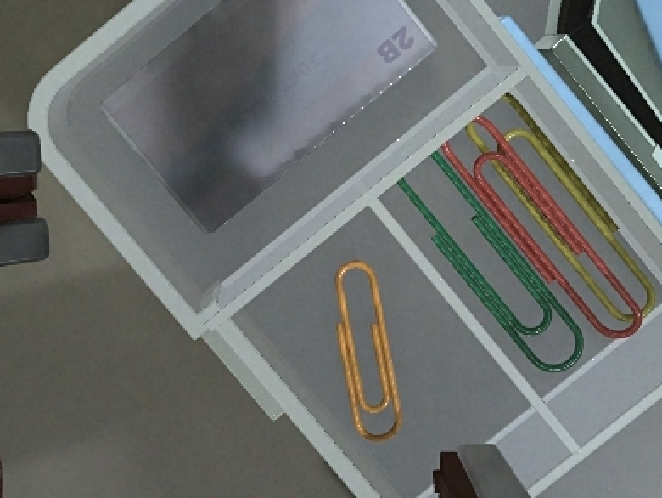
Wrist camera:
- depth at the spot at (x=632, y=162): 18.0 centimetres
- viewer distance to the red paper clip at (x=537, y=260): 19.2 centimetres
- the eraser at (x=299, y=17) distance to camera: 17.4 centimetres
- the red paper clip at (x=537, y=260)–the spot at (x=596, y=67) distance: 3.7 centimetres
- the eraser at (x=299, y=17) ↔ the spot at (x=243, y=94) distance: 1.5 centimetres
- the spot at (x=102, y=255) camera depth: 19.1 centimetres
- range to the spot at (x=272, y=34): 17.5 centimetres
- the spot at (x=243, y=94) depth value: 17.6 centimetres
